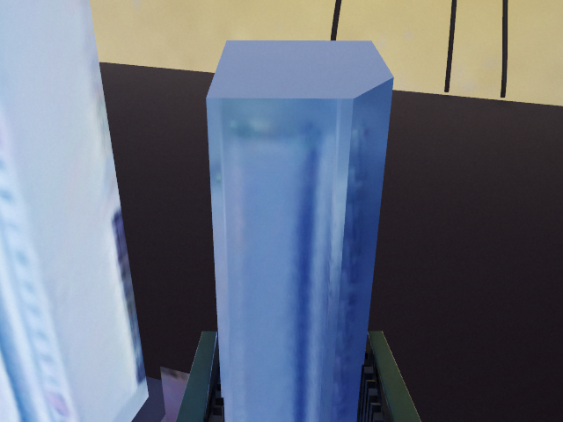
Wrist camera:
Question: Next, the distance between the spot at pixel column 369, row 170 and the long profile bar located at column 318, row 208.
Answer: 1.4 centimetres

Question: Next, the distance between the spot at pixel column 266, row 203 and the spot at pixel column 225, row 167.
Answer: 1.2 centimetres

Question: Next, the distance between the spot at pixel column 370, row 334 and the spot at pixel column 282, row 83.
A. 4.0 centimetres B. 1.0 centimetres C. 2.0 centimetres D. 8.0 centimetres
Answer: D. 8.0 centimetres

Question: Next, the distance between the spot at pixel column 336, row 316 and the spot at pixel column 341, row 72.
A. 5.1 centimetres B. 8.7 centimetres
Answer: A. 5.1 centimetres

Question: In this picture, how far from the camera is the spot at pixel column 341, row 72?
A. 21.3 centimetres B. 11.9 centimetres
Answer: B. 11.9 centimetres

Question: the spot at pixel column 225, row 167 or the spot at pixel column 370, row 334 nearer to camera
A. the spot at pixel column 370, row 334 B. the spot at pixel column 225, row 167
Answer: B. the spot at pixel column 225, row 167

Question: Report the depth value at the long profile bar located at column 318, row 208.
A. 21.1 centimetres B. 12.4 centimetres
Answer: B. 12.4 centimetres

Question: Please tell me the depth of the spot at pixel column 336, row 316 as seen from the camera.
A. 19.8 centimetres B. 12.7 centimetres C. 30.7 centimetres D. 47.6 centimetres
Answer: B. 12.7 centimetres

